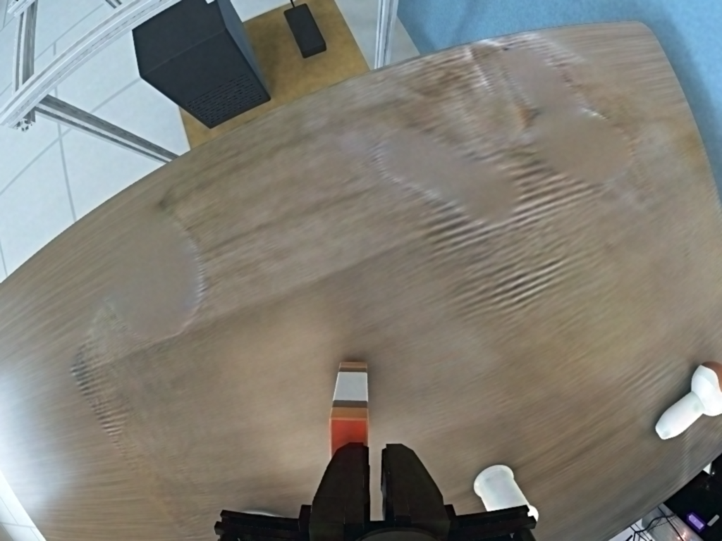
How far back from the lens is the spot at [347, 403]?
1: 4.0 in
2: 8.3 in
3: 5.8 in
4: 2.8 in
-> 3: 5.8 in
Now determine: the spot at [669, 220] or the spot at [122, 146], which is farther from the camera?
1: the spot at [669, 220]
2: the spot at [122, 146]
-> 2: the spot at [122, 146]
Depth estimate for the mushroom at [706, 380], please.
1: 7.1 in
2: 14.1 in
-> 1: 7.1 in
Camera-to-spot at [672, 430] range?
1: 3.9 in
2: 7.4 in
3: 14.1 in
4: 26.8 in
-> 2: 7.4 in
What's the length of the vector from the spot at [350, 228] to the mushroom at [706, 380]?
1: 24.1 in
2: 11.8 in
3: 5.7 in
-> 2: 11.8 in
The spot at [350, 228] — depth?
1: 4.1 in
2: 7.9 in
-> 2: 7.9 in
